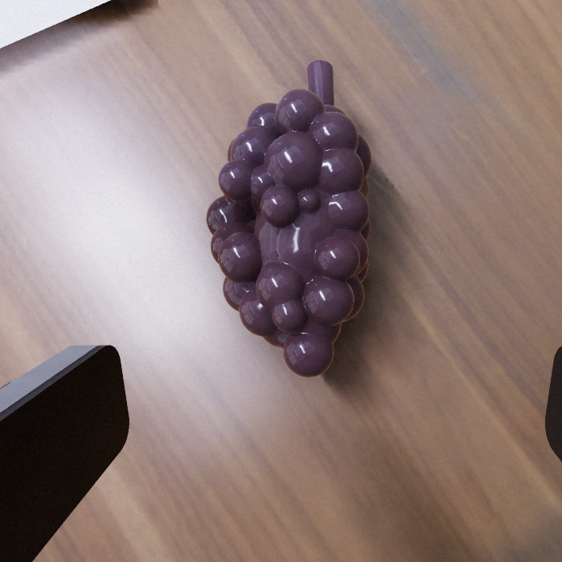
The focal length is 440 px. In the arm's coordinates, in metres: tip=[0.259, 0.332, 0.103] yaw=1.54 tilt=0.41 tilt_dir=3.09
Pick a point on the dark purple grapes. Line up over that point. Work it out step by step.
Dark purple grapes: pixel (305, 268)
Spot straight below the gripper: (335, 370)
Offset right in the image ≈ -0.012 m
Offset up in the image ≈ 0.042 m
Image right, in the arm's axes = (cos(yaw), sin(yaw)) = (cos(1.54), sin(1.54)) = (0.031, 1.000)
Image up, in the arm's axes = (-sin(yaw), cos(yaw)) = (-1.000, 0.031)
Move = offset right × image right + offset up × image up = -0.012 × (0.031, 1.000) + 0.042 × (-1.000, 0.031) = (-0.042, -0.011) m
Target = tip + move = (0.259, 0.332) + (-0.042, -0.011) = (0.217, 0.321) m
Length of the move = √((-0.042)² + (-0.011)²) = 0.043 m
Lined up before moving (within 0.02 m)? 0.043 ≥ 0.02, so no
